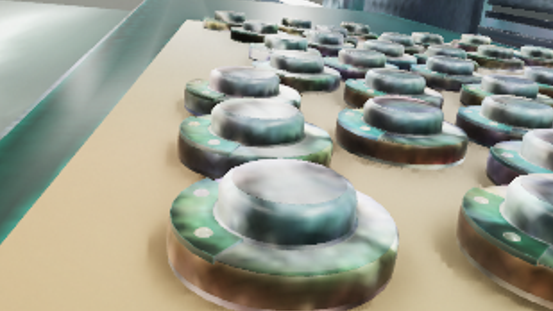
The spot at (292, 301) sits 6 centimetres from the camera.
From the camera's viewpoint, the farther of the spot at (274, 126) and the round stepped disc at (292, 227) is the spot at (274, 126).
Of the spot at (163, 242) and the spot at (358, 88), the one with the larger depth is the spot at (358, 88).
